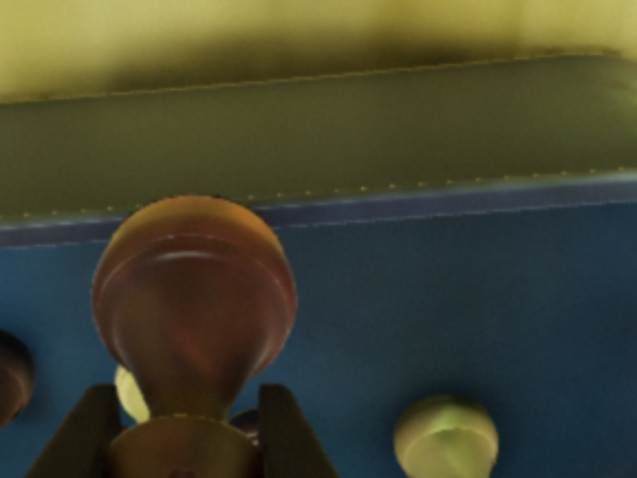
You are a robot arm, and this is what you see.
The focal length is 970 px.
Operator: Which of these two is further from the camera: the spot at pixel column 314, row 379, the spot at pixel column 170, row 122?
Robot: the spot at pixel column 314, row 379
Operator: Which is at a greater distance from the camera, the spot at pixel column 104, row 375 or the spot at pixel column 404, row 56?
Robot: the spot at pixel column 104, row 375
Operator: distance the spot at pixel column 404, row 56 and the spot at pixel column 104, row 375
Measure in cm.
Robot: 10.8 cm
Operator: What is the distance between the camera and the spot at pixel column 525, row 320 in cm?
Robot: 24.1 cm
Operator: Need depth of the spot at pixel column 594, row 344 from the camera. Measure in cm.
Robot: 24.8 cm
Operator: Can you estimate how far the spot at pixel column 14, row 329 is from the spot at pixel column 314, row 379 in cm?
Robot: 7.4 cm
Operator: I want to know how far the spot at pixel column 14, row 329 is from the camera. Measure in cm.
Robot: 22.8 cm
